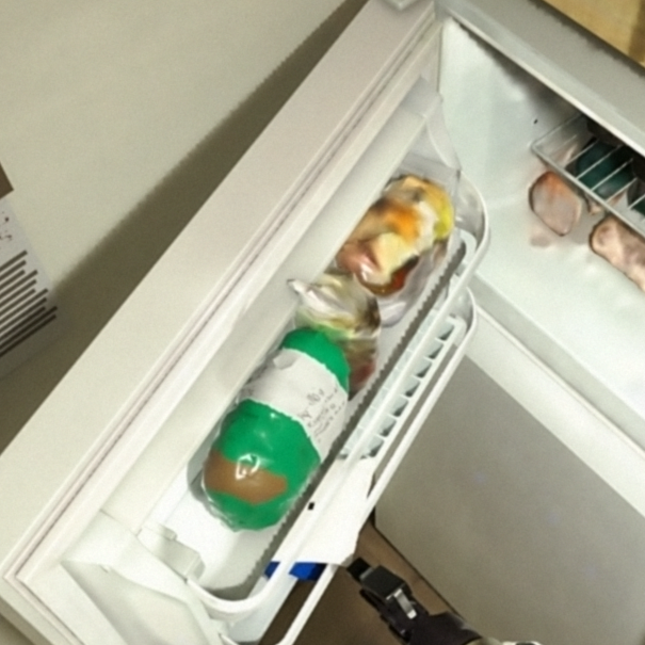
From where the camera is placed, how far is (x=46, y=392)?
128.8cm

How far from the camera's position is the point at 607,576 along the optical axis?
4.972 feet

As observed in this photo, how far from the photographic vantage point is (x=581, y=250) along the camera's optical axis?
58.11 inches

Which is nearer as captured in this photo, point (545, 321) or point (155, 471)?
point (155, 471)

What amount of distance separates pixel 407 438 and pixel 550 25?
502 millimetres

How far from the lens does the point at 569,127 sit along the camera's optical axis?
4.928 ft

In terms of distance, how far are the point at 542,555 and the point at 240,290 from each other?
37.92 inches

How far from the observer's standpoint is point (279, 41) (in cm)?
117.9

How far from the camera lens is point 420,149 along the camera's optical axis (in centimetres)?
116.1

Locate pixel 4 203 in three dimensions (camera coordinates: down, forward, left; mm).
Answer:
(-118, 1037, 316)

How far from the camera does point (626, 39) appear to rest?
955mm

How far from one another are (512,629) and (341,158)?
1.367 metres

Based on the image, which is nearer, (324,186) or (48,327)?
(324,186)

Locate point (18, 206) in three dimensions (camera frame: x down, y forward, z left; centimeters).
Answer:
(-11.7, 105.8, 30.9)

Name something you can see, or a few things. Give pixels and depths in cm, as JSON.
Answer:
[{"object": "freezer door", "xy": [122, 506], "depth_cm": 88.4}]

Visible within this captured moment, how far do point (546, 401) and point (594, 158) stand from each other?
364 mm

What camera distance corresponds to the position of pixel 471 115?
4.406 feet

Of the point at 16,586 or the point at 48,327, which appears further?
the point at 48,327
